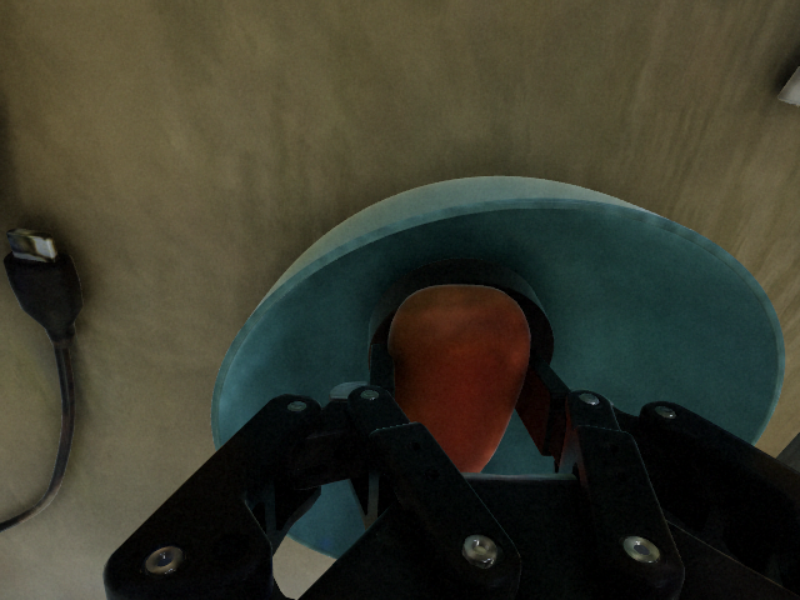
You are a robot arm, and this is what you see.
To center on the black cable located at (35,276), the arm must translate left.
Measured from the camera, the black cable located at (35,276) is 162 millimeters away.
In the gripper's camera frame, the direction toward the black cable located at (35,276) is up.
